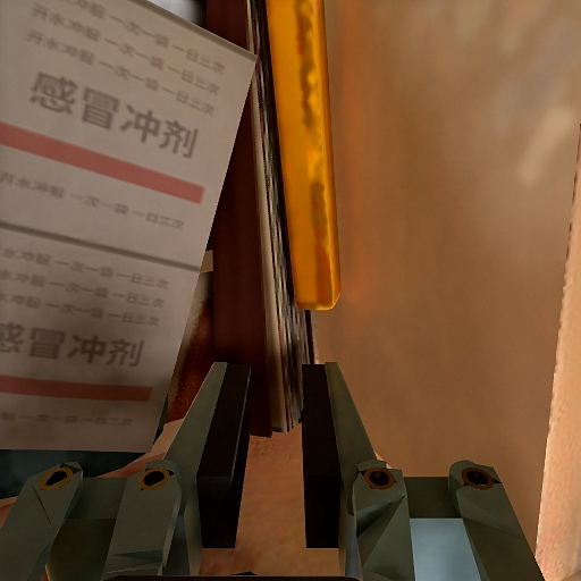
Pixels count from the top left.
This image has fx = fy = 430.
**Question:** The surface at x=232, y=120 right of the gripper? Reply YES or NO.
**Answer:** NO

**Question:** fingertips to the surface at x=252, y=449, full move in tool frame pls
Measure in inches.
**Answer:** left 0.4 in / down 1.6 in / forward 0.8 in

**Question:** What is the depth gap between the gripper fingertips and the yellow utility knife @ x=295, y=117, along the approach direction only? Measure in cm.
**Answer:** ~1.9 cm

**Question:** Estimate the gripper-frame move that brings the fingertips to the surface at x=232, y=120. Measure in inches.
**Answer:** left 0.5 in / up 3.4 in / forward 0.7 in

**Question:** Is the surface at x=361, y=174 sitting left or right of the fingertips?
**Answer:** right

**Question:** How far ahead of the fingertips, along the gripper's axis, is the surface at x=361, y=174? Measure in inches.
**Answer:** ~0.8 in

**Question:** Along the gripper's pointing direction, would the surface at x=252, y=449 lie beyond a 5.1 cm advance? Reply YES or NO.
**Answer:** NO

